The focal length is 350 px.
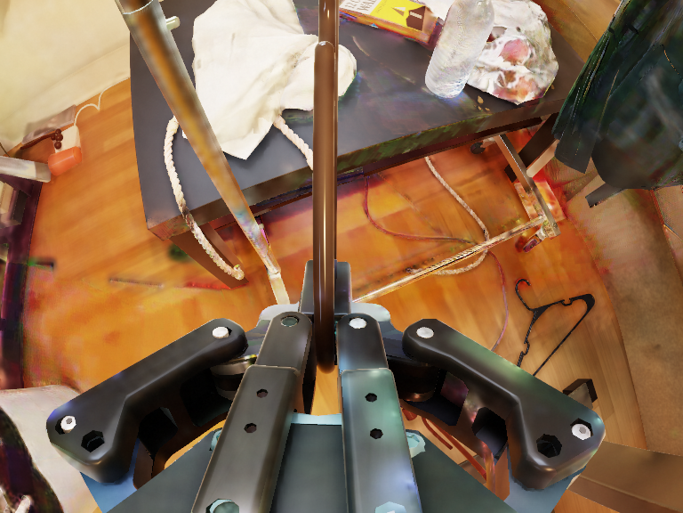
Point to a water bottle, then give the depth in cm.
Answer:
(459, 23), 35.0 cm

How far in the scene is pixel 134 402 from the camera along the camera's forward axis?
0.066 metres

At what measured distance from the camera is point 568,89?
0.522 metres

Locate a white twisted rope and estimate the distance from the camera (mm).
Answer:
[183, 207], 406 mm

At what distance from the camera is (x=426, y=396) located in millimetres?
92

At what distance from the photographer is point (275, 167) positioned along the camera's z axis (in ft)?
1.437

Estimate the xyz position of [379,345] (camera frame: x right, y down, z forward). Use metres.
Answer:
(0.010, 0.022, 0.086)

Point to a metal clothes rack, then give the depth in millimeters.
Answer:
(166, 69), 187 millimeters

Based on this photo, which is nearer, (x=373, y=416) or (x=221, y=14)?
(x=373, y=416)

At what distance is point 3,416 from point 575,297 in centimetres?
145.2

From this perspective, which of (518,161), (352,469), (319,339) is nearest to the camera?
(352,469)

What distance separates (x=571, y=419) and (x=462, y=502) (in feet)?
0.100

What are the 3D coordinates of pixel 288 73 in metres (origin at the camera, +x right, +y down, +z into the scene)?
(-0.070, -0.243, 0.418)

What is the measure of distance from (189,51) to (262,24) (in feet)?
0.480

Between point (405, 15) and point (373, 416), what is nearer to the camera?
point (373, 416)

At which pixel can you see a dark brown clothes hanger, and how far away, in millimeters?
[330, 90], 92 millimeters

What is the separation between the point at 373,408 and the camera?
63 mm

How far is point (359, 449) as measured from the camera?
0.179 ft

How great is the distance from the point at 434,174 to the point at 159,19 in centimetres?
88.6

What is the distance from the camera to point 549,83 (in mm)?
496

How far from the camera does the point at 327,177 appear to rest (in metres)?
0.095
